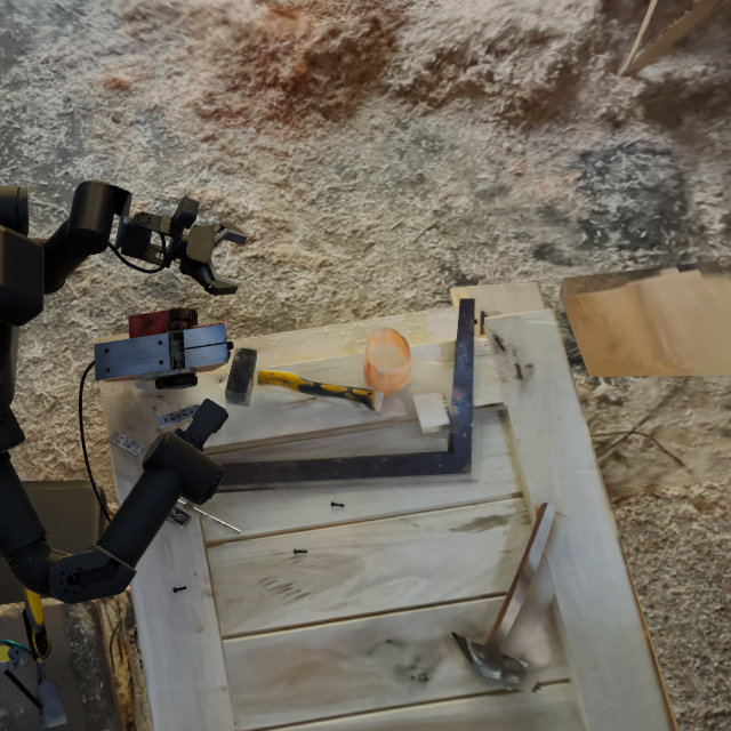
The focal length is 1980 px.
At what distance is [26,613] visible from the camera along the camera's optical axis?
3.635 m

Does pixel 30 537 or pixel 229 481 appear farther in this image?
pixel 229 481

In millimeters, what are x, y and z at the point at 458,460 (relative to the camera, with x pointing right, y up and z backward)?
(172, -176, -3671)

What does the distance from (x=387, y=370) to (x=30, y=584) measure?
32.16 inches

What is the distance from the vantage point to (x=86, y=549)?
14.053ft

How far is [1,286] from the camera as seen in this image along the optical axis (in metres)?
3.180

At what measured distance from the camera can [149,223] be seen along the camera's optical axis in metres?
3.567

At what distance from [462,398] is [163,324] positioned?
57.7 cm

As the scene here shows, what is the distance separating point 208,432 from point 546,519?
637 millimetres

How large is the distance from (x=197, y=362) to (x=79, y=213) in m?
0.347

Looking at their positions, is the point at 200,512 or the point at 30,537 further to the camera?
the point at 200,512

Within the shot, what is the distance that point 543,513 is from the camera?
358.6cm

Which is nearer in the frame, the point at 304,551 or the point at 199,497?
the point at 199,497

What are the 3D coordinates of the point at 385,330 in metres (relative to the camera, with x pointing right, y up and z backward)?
(0.037, 0.065, -3.714)

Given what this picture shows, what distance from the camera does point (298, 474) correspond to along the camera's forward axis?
3.645m

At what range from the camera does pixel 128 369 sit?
3.683 meters

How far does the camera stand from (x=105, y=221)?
11.707 ft
